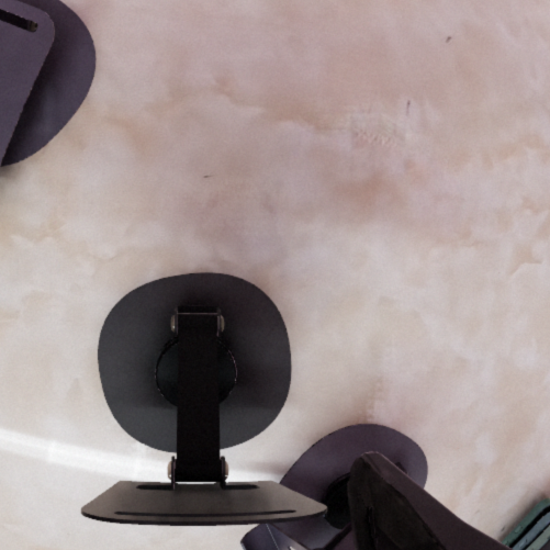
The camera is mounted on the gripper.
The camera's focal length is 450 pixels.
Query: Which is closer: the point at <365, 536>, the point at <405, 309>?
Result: The point at <365, 536>.
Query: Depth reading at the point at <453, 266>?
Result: 0.209 metres.
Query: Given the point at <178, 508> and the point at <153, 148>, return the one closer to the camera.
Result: The point at <178, 508>.
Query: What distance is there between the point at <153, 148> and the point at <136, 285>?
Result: 0.058 metres.
